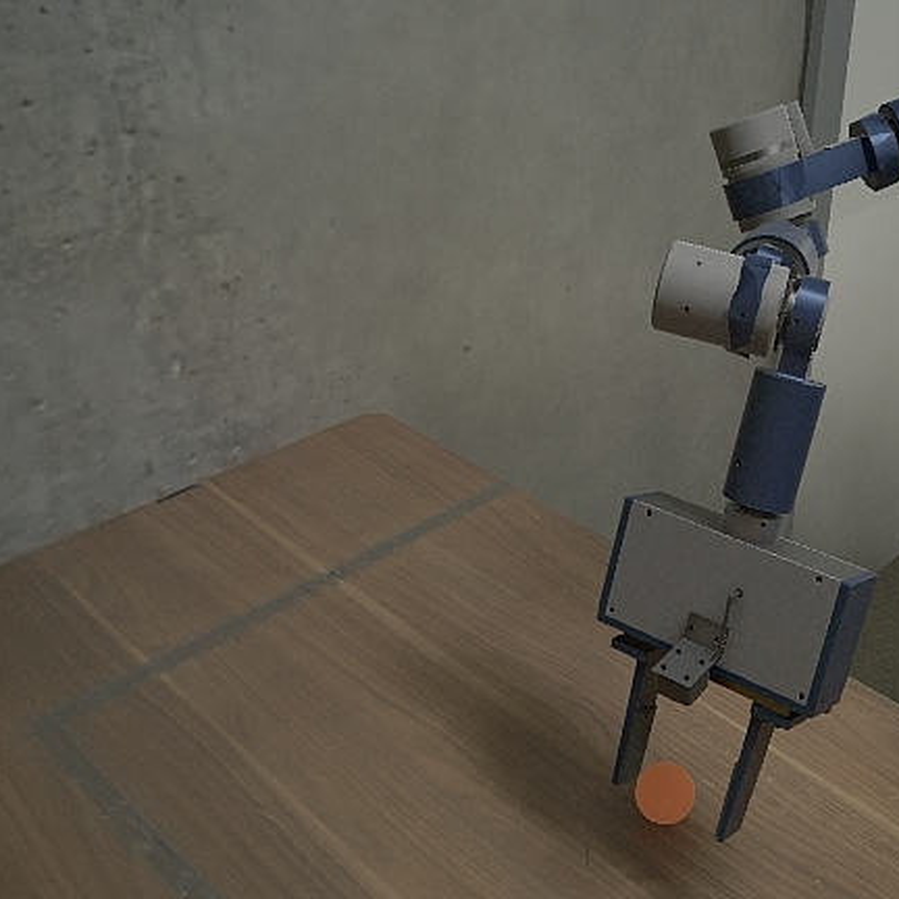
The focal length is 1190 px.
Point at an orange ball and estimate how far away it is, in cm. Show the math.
Position in the image: (656, 791)
Edge pixels: (664, 761), (664, 823)
Size in pixels = 823 - 761 = 62 px
Actual size: about 4.1 cm
Distance from the camera = focal length * actual size / size in pixels = 1190 * 4.1 / 62 = 78.7 cm
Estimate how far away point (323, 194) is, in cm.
119.4
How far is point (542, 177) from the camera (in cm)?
141.3
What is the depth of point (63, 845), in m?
0.807
